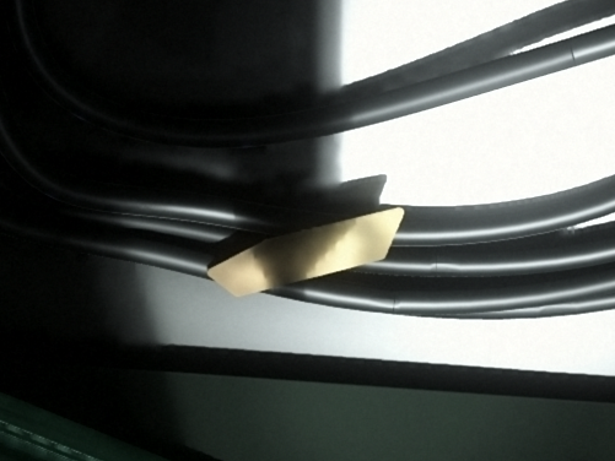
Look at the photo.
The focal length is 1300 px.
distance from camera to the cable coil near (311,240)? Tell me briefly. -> 268 mm from the camera.
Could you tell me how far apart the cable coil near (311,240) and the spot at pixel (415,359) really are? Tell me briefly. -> Roughly 43 mm in a straight line.
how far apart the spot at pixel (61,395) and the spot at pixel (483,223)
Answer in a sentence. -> It's about 98 mm.
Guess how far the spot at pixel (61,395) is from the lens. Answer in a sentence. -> I'd say 283 mm.
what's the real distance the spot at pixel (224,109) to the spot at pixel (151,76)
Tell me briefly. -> Approximately 16 mm.
